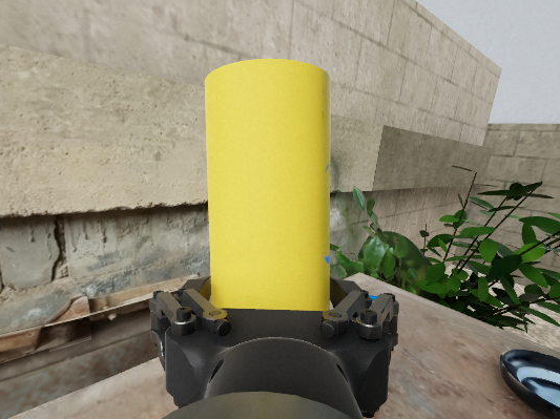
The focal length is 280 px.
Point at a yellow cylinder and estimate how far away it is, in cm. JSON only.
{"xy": [263, 108], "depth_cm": 16.4}
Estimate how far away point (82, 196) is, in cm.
61.3
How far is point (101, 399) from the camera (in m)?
0.250
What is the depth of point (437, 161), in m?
1.748
